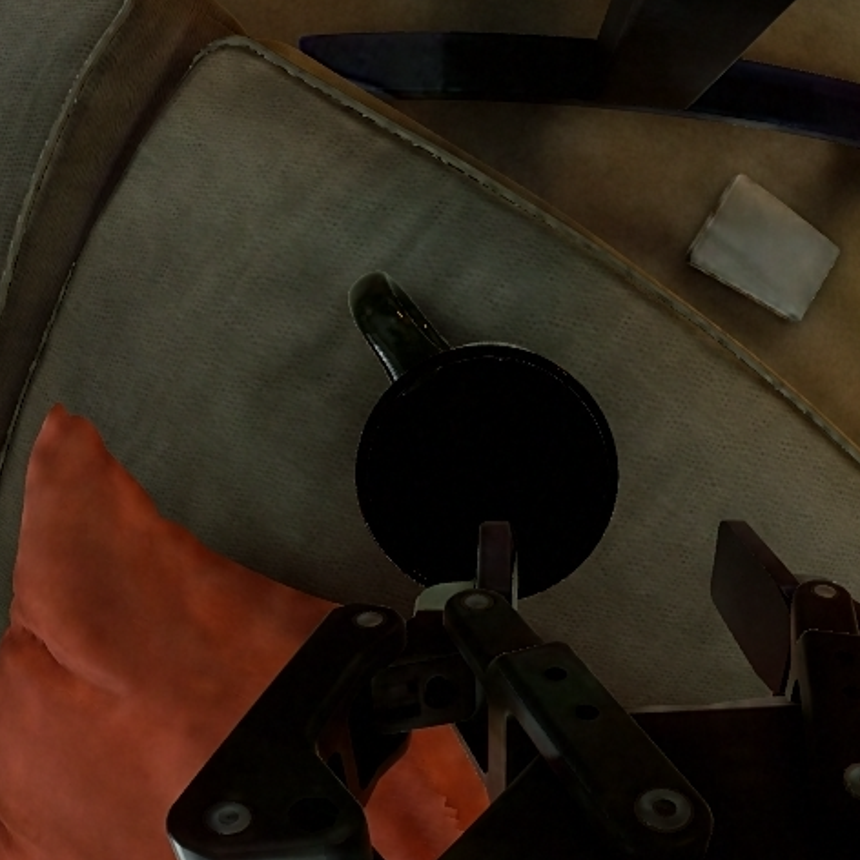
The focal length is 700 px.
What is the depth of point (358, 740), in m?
0.117
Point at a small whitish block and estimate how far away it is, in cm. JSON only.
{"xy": [791, 274], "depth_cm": 65.3}
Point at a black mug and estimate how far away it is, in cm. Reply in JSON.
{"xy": [440, 436], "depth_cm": 30.3}
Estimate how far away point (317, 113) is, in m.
0.280
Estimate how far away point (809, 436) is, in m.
0.314
